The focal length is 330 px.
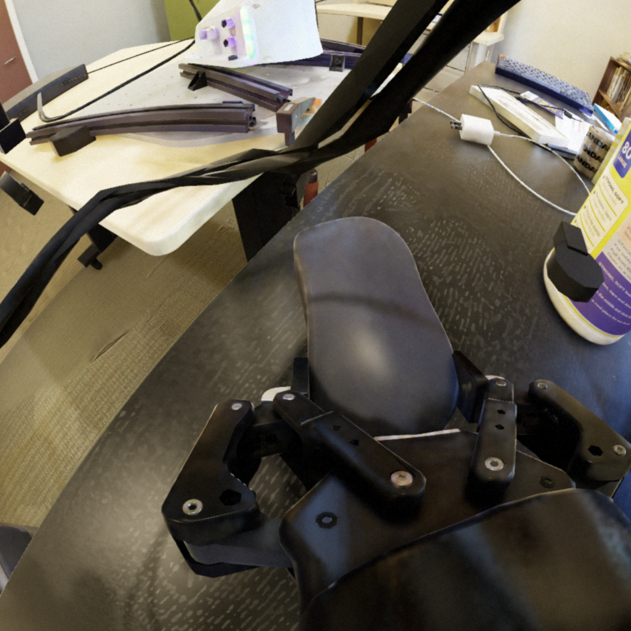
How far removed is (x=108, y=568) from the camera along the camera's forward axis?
131 mm

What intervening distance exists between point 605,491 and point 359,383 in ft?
0.361

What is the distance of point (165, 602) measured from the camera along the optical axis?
0.407 feet

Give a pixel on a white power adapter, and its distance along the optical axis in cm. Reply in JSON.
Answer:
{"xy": [478, 134], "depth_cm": 35.1}

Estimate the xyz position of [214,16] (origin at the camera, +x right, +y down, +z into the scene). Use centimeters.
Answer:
(-14.3, -41.6, 30.2)

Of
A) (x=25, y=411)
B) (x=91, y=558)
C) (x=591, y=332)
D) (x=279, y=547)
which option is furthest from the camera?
(x=25, y=411)

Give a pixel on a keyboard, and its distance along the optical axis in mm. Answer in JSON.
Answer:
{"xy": [532, 75], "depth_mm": 587}

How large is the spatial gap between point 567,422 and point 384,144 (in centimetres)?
35.8

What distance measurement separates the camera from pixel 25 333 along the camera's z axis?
1038 mm

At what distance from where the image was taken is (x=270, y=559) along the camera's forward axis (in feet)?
0.208

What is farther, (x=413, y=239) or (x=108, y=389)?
(x=108, y=389)

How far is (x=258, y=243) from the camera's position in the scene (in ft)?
1.543

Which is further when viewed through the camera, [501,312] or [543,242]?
[543,242]

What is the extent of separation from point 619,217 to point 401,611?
9.54 inches

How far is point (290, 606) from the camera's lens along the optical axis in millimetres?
128

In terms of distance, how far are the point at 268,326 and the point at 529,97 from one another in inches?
31.31

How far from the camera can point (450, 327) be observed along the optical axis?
22.0 cm

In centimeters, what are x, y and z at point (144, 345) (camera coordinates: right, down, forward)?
(-59.1, 10.4, 101.7)

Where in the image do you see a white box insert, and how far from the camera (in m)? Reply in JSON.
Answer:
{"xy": [503, 99], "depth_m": 0.460}

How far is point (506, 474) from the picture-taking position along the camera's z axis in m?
0.064
